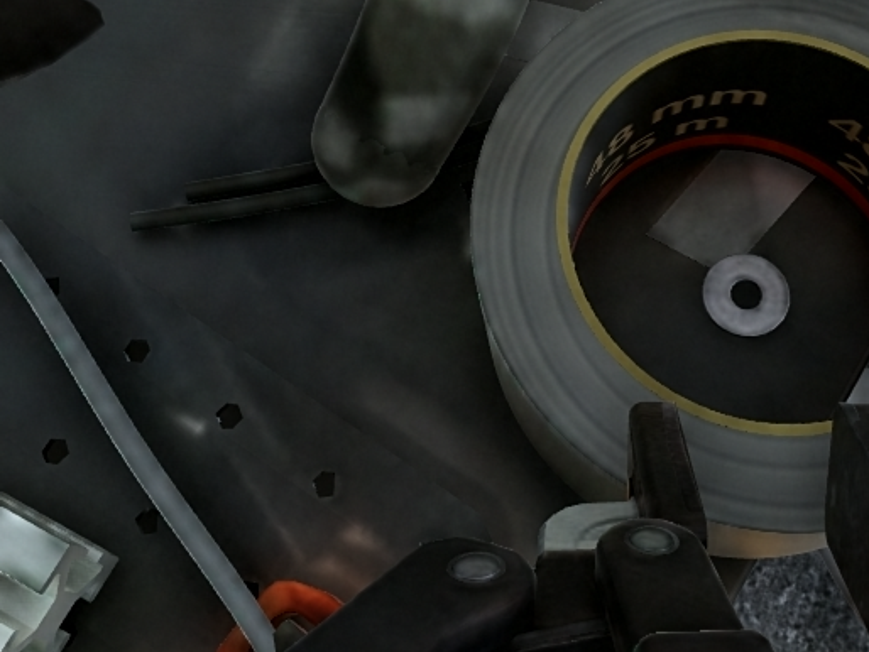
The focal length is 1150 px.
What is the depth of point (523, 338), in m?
0.20
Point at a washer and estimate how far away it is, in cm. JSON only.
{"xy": [727, 313], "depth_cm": 25.5}
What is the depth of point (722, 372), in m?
0.25
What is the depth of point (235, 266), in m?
0.26
